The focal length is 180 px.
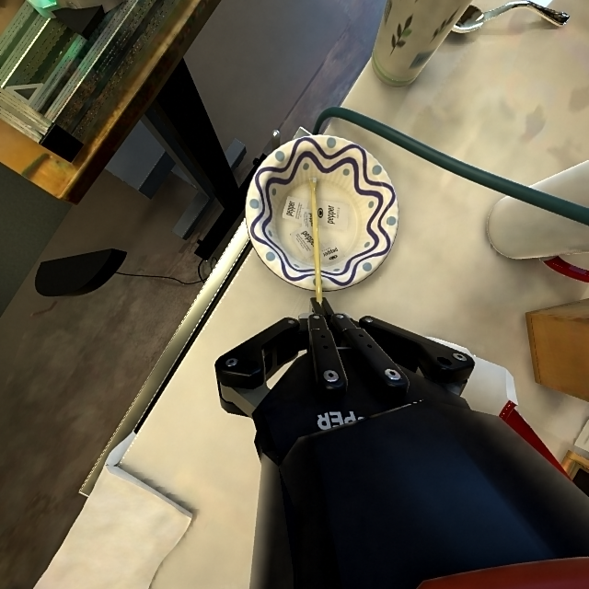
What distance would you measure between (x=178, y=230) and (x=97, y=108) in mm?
714

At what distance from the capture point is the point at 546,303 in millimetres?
225

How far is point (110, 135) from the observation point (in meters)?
0.305

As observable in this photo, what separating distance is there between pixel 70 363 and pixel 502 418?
1.675 m

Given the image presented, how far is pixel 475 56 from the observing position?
0.214m

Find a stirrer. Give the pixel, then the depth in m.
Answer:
(317,250), 0.169 m

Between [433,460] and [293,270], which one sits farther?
[293,270]

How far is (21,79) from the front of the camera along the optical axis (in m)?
0.260

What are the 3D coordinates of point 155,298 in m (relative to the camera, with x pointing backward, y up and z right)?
(-1.025, -0.024, -0.798)

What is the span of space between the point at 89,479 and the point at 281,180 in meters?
0.466

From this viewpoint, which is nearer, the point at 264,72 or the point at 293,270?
the point at 293,270

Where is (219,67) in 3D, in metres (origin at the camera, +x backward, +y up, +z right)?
(-1.023, 1.296, -0.429)

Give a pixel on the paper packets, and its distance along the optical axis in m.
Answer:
(303, 215), 0.199 m

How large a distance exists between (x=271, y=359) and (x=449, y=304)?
23.3 cm

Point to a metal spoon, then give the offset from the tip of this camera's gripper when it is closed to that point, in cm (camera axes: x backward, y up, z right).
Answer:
[476,16], offset (-3.5, 33.3, 18.8)

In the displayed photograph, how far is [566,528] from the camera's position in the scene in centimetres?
2.4

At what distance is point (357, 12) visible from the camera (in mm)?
1065

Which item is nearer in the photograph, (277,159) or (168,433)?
(277,159)

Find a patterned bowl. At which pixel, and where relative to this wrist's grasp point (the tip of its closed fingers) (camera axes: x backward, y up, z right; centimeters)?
(326, 163), offset (-1.2, 14.7, 1.1)

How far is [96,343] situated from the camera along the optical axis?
3.313ft

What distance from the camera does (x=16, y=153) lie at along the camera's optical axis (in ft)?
0.948

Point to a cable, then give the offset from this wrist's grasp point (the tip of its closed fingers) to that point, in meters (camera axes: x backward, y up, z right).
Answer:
[545, 203], offset (0.044, 0.077, 0.158)
